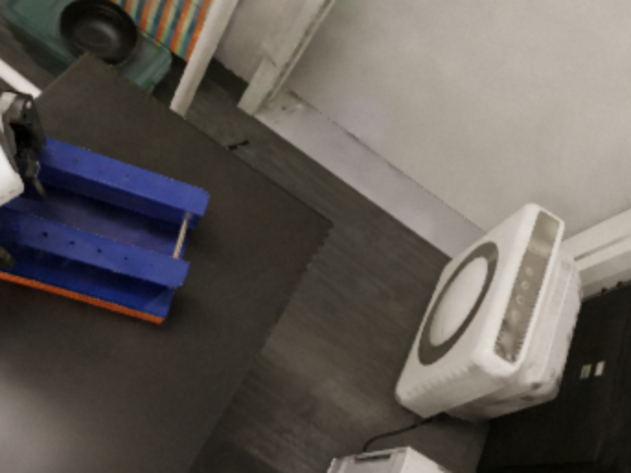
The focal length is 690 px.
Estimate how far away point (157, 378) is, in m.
0.610
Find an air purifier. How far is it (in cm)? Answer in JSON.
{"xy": [473, 359], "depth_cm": 135.8}
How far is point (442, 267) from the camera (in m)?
1.950
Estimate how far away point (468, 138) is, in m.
1.781
